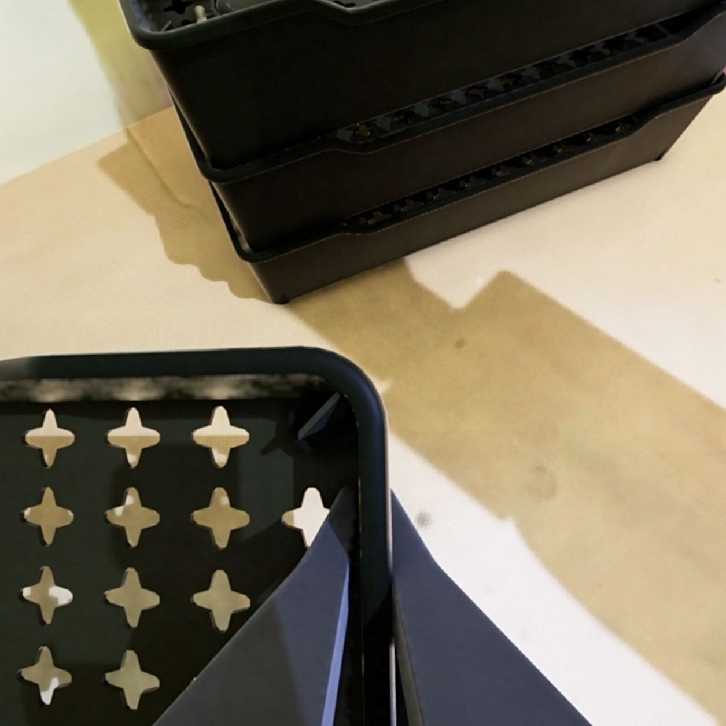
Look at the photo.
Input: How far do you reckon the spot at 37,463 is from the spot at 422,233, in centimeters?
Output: 23.9 cm
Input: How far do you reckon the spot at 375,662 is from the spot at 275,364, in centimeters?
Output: 4.6 cm
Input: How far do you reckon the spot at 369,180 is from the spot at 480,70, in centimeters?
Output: 7.0 cm
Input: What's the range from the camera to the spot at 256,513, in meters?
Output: 0.122 m
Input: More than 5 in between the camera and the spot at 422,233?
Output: Yes
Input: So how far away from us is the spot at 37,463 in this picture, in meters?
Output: 0.129 m
